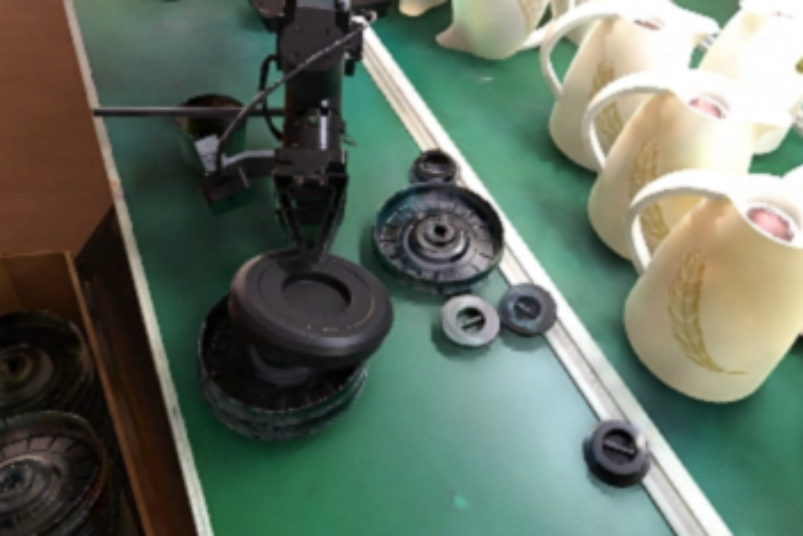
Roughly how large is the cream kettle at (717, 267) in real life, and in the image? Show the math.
Actual size ≈ 21.6 cm
Edges: (639, 356), (793, 183)
Size in pixels = sqrt((793 - 639)^2 + (356 - 183)^2) = 232 px
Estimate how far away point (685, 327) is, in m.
0.621
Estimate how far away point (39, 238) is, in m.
1.513
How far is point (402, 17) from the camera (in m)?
1.073
